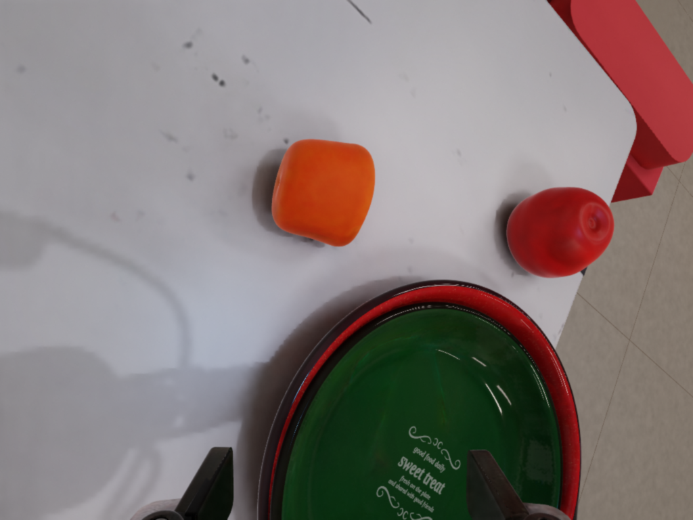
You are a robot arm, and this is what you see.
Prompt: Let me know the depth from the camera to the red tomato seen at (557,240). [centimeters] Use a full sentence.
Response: The red tomato seen at (557,240) has a depth from the camera of 33 cm.

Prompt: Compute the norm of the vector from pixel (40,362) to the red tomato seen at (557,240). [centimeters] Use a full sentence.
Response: In the real scene, pixel (40,362) and the red tomato seen at (557,240) are separated by 33 cm, point to point.

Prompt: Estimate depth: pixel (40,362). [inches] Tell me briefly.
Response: Looking through the camera, pixel (40,362) is about 9 in away.

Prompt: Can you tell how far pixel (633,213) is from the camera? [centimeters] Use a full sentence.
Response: Seen from the camera, pixel (633,213) lies at a depth of 136 cm.

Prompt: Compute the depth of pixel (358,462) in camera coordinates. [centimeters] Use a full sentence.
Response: Seen from the camera, pixel (358,462) lies at a depth of 28 cm.

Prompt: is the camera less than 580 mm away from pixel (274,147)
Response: yes

